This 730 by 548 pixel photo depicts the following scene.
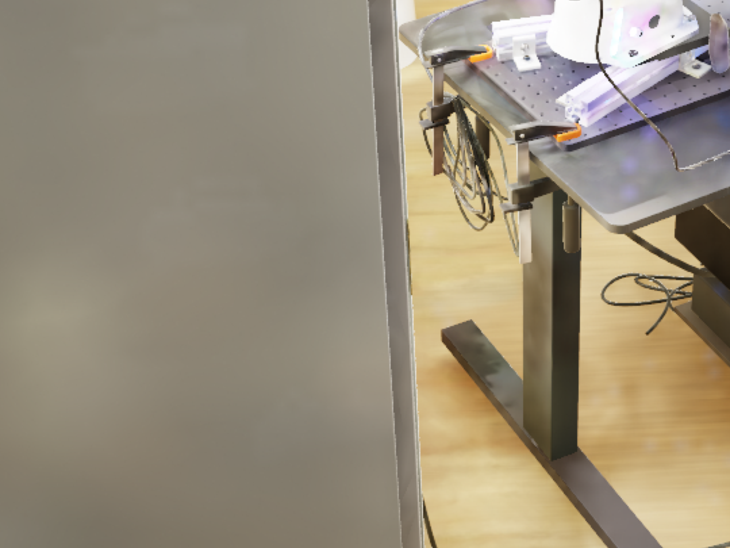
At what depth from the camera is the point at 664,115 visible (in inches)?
104.76

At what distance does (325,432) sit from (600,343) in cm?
127.5

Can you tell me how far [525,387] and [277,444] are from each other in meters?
0.938

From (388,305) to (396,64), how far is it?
12.37 inches

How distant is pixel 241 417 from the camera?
7.122ft

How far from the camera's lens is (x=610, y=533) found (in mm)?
2927

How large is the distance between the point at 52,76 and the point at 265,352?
0.432 m

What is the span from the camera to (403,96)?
4.083 metres

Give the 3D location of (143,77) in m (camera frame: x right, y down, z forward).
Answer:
(-0.223, -0.198, 1.880)

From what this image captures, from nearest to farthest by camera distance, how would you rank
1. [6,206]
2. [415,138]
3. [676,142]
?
1. [6,206]
2. [676,142]
3. [415,138]

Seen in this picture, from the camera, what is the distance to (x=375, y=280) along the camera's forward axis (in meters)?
2.079

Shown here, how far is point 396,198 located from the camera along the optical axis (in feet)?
6.731

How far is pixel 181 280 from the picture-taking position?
2.040 meters

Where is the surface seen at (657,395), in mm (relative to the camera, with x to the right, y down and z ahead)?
(513, 213, 3264)

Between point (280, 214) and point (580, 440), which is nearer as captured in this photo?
point (280, 214)

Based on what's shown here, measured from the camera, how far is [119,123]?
6.261ft

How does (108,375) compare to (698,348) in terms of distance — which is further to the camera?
(698,348)

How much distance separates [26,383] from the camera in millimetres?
2094

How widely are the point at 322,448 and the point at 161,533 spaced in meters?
0.228

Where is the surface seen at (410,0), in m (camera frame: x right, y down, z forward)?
(0.100, -0.604, 4.124)

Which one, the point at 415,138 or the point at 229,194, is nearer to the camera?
the point at 229,194

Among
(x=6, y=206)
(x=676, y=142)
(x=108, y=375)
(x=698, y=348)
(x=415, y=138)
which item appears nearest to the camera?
(x=6, y=206)

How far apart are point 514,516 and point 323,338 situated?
1029 mm
